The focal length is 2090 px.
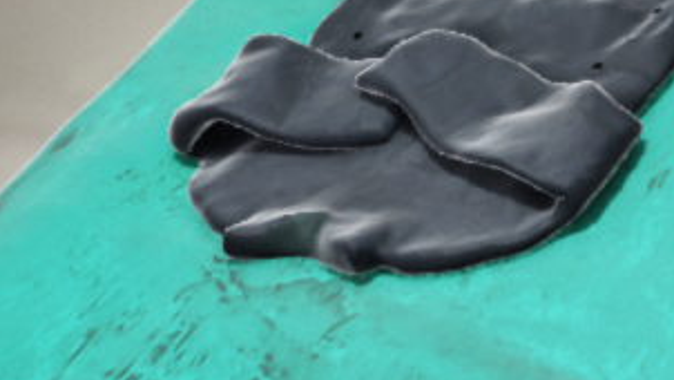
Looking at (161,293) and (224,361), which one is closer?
(224,361)

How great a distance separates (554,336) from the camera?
2.100m

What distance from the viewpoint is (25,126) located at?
4030 mm

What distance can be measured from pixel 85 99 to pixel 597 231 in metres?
1.968

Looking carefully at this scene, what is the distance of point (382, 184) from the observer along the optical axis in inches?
94.47

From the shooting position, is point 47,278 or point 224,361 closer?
point 224,361

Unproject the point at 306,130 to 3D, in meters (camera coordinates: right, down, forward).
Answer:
(-0.036, -0.070, 2.489)

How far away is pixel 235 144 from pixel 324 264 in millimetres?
297

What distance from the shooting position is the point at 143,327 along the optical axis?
2.371 metres

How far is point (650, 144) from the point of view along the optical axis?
230.7cm

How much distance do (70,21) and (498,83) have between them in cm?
204.8

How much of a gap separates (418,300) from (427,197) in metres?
0.160

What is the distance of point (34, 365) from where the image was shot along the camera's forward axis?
2.396 m

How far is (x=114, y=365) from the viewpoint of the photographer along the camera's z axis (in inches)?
92.07

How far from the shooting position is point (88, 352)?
2378mm

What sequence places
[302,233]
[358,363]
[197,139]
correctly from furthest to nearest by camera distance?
[197,139]
[302,233]
[358,363]

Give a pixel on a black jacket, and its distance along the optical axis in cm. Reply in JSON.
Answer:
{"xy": [498, 50], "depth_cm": 249.7}

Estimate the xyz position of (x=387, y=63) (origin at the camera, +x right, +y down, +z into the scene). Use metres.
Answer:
(0.059, -0.149, 2.469)
